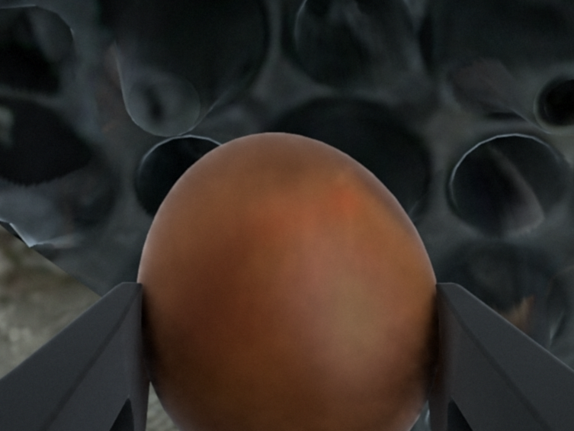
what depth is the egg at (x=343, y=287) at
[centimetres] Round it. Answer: 10cm
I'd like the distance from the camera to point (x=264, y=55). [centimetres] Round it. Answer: 17cm
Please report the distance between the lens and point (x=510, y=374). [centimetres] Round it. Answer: 8cm
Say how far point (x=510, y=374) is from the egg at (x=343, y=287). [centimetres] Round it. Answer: 2cm
